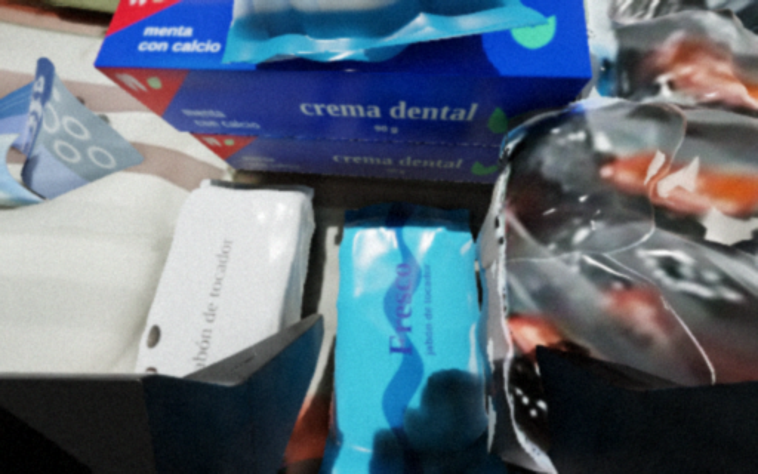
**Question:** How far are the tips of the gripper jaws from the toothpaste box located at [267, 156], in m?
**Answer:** 0.105 m

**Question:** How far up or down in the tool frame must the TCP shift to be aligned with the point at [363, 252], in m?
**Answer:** up by 0.031 m

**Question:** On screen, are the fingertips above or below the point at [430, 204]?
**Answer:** below

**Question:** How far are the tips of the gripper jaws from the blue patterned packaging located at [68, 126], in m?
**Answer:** 0.189 m

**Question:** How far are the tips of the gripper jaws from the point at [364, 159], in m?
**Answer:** 0.078 m

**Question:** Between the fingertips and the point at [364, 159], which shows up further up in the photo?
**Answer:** the point at [364, 159]

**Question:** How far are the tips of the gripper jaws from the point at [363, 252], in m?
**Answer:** 0.036 m

